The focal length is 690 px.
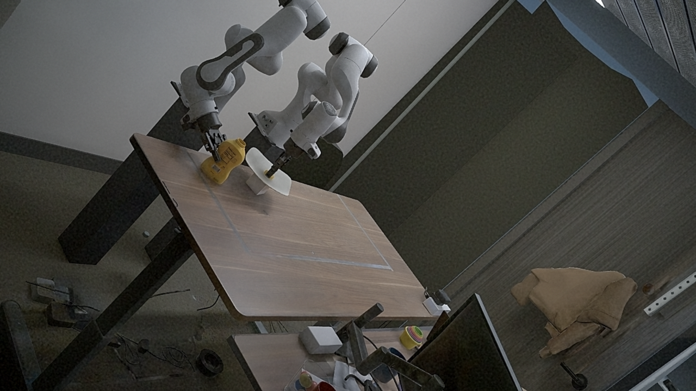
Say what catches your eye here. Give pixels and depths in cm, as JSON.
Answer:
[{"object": "paper", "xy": [341, 366], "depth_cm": 219.8}, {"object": "white plate", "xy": [280, 184], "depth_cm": 260.3}, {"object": "white box", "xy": [318, 341], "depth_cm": 210.7}, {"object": "yellow mustard bottle", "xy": [234, 151], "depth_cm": 233.0}]

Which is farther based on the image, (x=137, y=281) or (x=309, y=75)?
(x=309, y=75)

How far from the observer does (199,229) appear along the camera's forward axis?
81.16 inches

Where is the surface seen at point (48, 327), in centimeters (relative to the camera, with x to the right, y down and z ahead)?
(-112.1, 49.4, 257.8)

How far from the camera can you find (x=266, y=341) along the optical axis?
198.7cm

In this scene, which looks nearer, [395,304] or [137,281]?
[137,281]

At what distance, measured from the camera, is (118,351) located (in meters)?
2.756

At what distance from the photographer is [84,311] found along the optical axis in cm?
276.8

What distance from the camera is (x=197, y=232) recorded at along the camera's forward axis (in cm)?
203.8

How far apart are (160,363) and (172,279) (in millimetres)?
589

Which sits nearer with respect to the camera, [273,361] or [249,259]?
[273,361]

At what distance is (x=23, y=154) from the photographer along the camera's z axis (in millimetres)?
3223

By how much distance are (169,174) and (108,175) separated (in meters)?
1.640

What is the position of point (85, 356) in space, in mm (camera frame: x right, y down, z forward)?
(-833, 512, 2187)

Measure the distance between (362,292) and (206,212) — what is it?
0.751m

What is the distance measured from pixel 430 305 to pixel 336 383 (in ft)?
3.289

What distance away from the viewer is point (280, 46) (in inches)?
92.29

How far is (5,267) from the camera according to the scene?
8.648 feet
